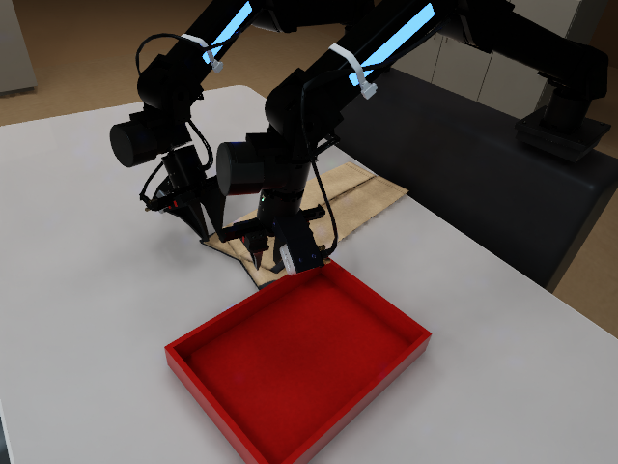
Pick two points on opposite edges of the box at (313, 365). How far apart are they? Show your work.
True size ≈ 22.1 cm
Edges: (255, 292), (354, 418)
Size in the image = √((354 − 255)² + (418 − 292)²) = 160 px
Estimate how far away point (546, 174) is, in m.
0.768
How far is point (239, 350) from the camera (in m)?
0.609
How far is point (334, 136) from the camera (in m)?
0.529
